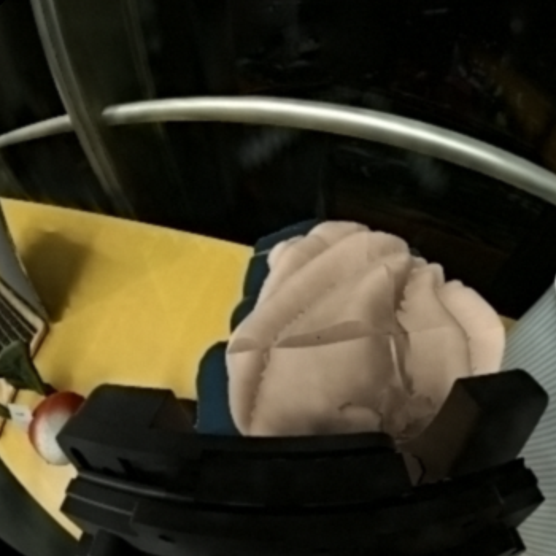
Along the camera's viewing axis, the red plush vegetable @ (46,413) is 21.9 cm out.
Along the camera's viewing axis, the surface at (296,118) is 30.5 cm out.
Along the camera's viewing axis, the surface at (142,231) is 46.2 cm out.
